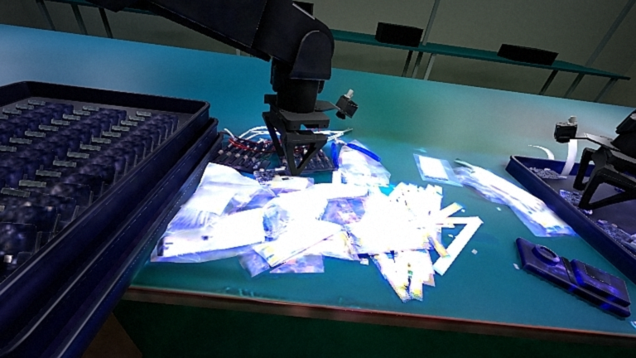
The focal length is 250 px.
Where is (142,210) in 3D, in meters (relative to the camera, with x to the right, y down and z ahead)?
(-0.186, 0.034, 0.263)

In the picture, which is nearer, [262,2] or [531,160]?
[262,2]

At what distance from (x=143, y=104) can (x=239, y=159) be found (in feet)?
0.654

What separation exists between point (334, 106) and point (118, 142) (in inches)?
11.14

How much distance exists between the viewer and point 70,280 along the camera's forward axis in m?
0.192

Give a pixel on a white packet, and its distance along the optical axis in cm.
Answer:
(444, 174), 49.8 cm

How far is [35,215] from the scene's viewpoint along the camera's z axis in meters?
0.196

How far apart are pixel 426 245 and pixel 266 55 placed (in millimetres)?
311

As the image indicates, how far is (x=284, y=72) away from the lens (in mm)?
311

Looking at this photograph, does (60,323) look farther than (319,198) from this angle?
No

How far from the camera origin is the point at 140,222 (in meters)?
0.268

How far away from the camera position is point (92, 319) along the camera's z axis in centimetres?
20.1

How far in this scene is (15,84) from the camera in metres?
0.416

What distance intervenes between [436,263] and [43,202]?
0.407 metres

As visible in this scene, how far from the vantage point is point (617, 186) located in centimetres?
38.7

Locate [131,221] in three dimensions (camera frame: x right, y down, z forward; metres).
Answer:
(-0.186, 0.043, 0.248)

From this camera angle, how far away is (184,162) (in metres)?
0.342
